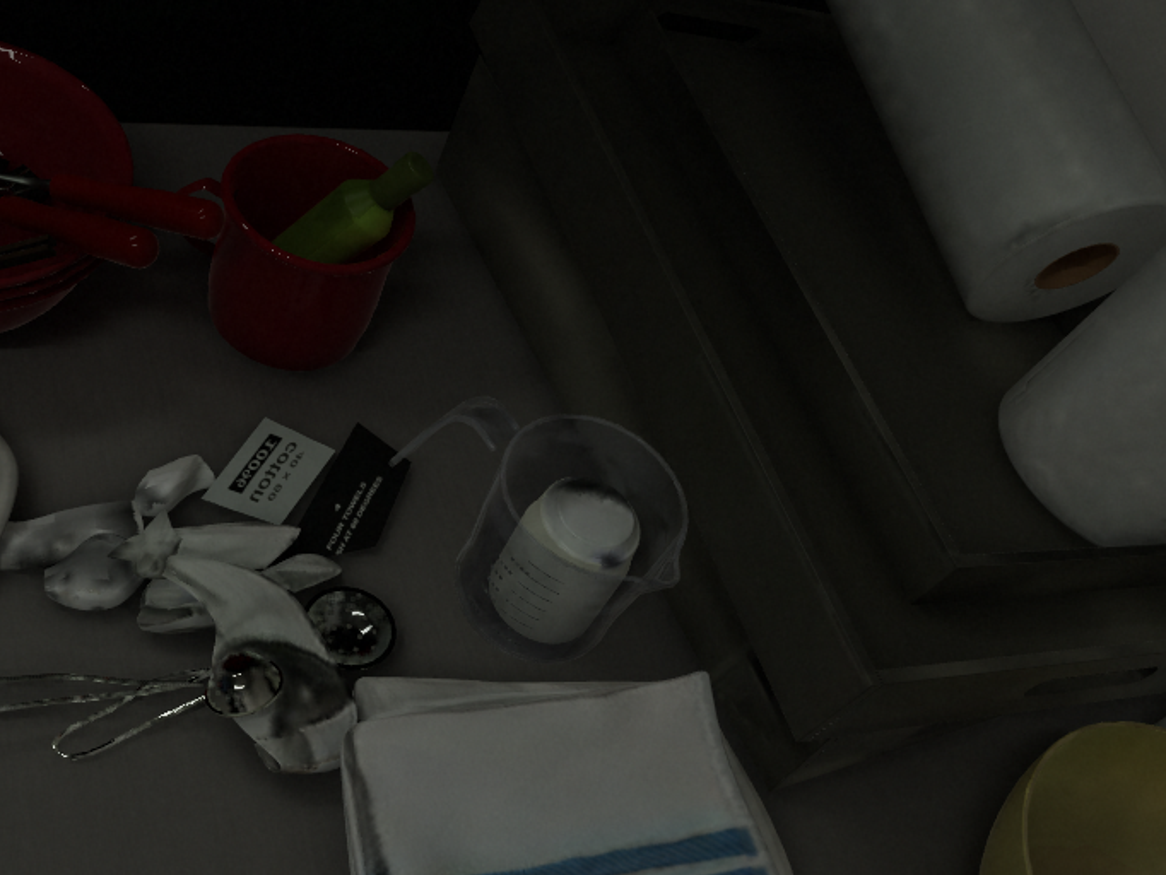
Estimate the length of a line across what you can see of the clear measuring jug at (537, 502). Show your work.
True size ~ 11.1 cm
Endpoints: (463, 403), (620, 613)
Size in pixels = sqrt((620 - 463)**2 + (613 - 403)**2) = 262 px
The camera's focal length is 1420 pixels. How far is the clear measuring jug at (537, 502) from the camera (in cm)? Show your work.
Distance = focal length * true size / size in pixels = 1420 * 11.1 / 262 = 60.2 cm
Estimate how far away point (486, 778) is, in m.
0.525
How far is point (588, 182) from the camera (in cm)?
66.5
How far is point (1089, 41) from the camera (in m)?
0.720
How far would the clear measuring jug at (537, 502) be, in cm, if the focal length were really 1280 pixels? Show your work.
Distance = focal length * true size / size in pixels = 1280 * 11.1 / 262 = 54.2 cm
